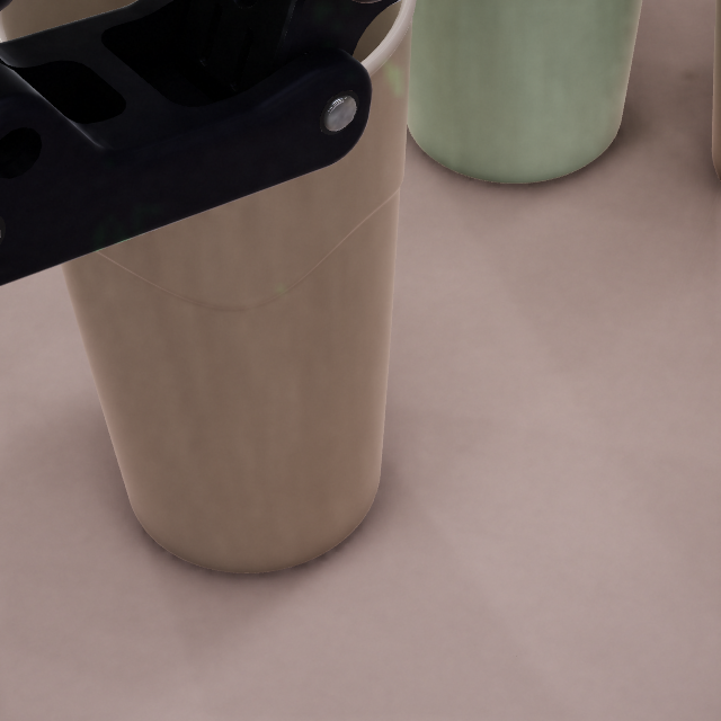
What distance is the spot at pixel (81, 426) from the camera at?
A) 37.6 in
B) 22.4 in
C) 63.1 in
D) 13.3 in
B)
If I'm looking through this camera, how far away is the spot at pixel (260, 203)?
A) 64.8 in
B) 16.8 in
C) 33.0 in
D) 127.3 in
B)
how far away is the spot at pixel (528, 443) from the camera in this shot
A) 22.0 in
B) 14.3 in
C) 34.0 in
A)
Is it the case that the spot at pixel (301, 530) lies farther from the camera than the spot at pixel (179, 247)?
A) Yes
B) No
A)
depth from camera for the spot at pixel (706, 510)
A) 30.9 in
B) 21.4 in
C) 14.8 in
B)
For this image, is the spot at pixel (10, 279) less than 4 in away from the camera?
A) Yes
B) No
B)
